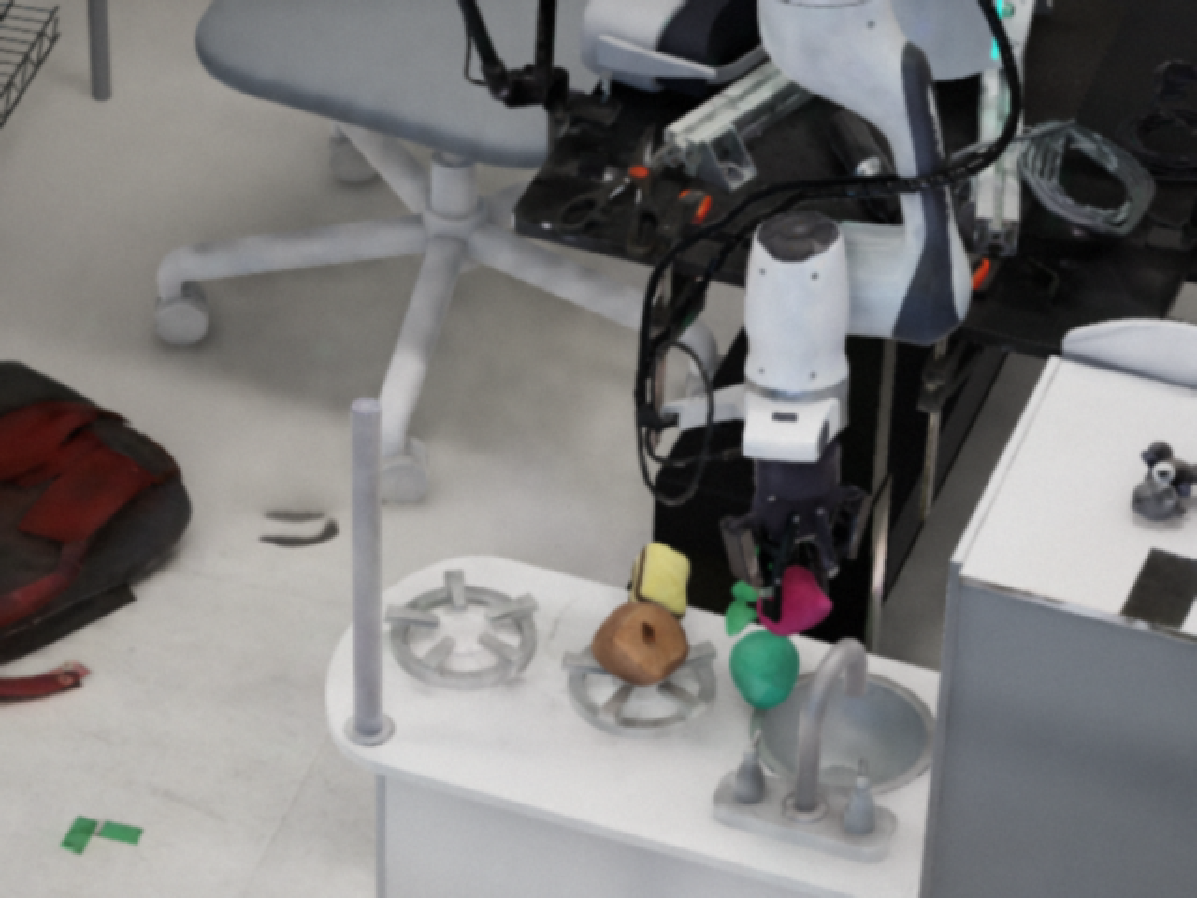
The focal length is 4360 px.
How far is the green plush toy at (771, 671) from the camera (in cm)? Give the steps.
Actual size ~ 6.2 cm
Endpoints: (729, 658), (796, 680)
Apparent size = sqrt((796 - 729)**2 + (680 - 658)**2) = 71 px
Depth = focal length * actual size / apparent size = 4360 * 6.2 / 71 = 380.7 cm
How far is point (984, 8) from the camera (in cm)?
363.0
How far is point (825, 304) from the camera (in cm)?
360.4
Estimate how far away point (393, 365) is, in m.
4.76
